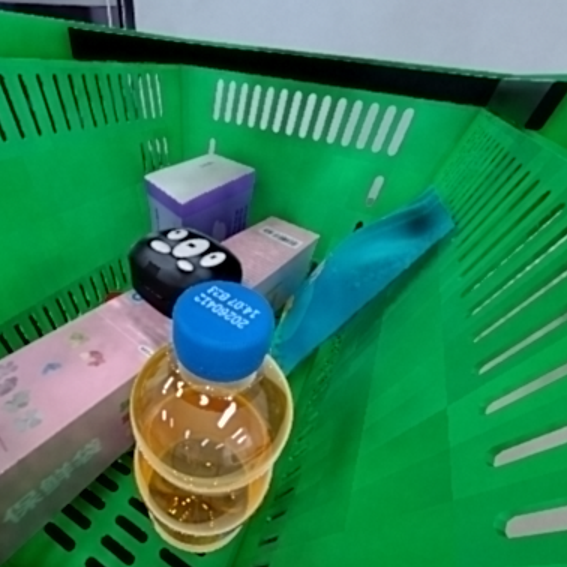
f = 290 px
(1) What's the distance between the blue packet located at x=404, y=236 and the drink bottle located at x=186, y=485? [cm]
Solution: It's about 16.2 cm.
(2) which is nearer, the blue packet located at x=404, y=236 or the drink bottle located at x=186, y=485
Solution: That's the drink bottle.
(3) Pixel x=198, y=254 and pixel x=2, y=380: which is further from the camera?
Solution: I'd go with pixel x=198, y=254.
